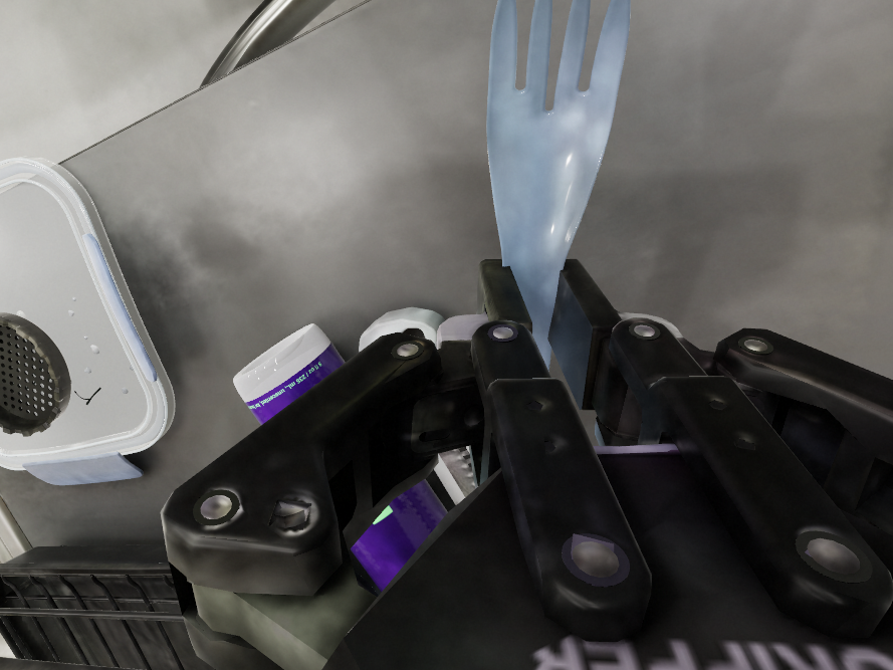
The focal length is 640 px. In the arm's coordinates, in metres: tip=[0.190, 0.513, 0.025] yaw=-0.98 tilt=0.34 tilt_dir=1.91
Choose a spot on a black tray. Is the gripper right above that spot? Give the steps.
Black tray: at (97, 565)
Where the gripper would land: (559, 210)
Gap right in the picture ~ -0.230 m
Gap up in the picture ~ -0.205 m
Picture right, in the arm's axes = (cos(yaw), sin(yaw)) = (cos(-0.98), sin(-0.98)) = (0.557, -0.830)
Picture up, in the arm's axes = (-sin(yaw), cos(yaw)) = (0.830, 0.557)
Move = gap right * picture right + gap up * picture up = -0.230 * (0.557, -0.830) + (-0.205) * (0.830, 0.557) = (-0.298, 0.077) m
New position = tip + move = (0.190, 0.513) + (-0.298, 0.077) = (-0.108, 0.590) m
Distance to move = sqrt((-0.298)**2 + 0.077**2) = 0.308 m
Lined up (within 0.02 m)? 0.308 >= 0.02, so no
